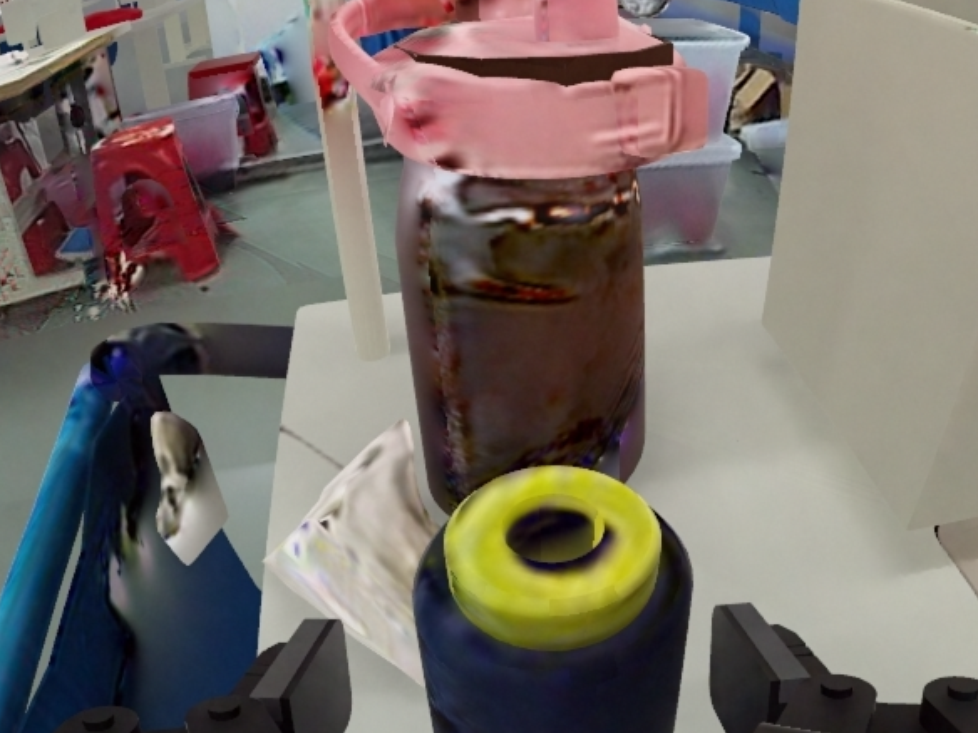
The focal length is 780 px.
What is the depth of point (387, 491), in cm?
25.1
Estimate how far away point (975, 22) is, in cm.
17.0
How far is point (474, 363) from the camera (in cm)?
22.4
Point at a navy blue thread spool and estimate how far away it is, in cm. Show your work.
Location: (514, 707)
Opposite edges: (420, 658), (687, 621)
Apparent size = √((687 - 420)² + (658 - 621)²) = 270 px
Physical size ≈ 4.4 cm
Distance from the camera = focal length × physical size / apparent size = 780 × 4.4 / 270 = 12.7 cm
